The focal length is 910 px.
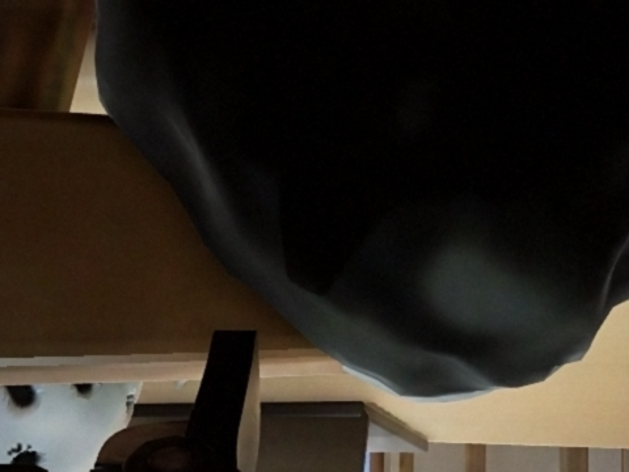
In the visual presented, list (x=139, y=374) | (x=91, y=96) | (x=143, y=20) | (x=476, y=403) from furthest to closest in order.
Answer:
(x=476, y=403), (x=91, y=96), (x=139, y=374), (x=143, y=20)

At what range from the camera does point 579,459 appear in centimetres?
116.2

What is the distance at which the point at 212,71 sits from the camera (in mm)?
168

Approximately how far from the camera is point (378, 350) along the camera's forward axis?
185 mm

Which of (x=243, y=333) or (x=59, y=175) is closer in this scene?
(x=243, y=333)

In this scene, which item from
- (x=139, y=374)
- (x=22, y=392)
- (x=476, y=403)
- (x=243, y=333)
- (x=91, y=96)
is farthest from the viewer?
(x=476, y=403)

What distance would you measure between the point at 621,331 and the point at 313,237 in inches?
15.57

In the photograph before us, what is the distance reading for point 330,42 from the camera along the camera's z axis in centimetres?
15.8

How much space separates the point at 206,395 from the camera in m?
0.133

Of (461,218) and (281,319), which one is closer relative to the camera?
(461,218)

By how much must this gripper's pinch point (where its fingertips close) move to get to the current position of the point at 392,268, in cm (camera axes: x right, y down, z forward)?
(-1.8, -1.6, 0.3)

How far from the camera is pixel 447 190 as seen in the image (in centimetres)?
16.0

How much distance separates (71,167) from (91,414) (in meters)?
0.377

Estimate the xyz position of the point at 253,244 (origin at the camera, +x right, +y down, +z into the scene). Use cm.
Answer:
(-1.2, 0.2, 18.0)

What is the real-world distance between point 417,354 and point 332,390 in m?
0.567

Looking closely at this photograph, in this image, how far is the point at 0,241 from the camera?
198 mm

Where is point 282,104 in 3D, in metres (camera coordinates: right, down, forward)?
(-0.006, -0.024, 0.165)

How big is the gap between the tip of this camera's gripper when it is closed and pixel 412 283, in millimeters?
20

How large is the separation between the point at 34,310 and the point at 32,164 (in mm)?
35

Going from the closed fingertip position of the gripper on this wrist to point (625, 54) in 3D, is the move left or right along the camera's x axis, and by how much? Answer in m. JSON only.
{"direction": "right", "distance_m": 0.022}

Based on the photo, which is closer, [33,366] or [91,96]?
[33,366]

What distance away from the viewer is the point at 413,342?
0.180 metres

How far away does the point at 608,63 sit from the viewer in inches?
6.23

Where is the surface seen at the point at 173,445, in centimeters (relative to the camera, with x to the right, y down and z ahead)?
(-1.8, 2.6, 11.4)

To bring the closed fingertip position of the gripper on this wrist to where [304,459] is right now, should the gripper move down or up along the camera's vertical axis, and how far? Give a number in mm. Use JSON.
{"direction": "down", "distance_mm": 168}

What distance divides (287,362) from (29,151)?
0.248 feet

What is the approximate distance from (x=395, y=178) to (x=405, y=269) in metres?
0.019
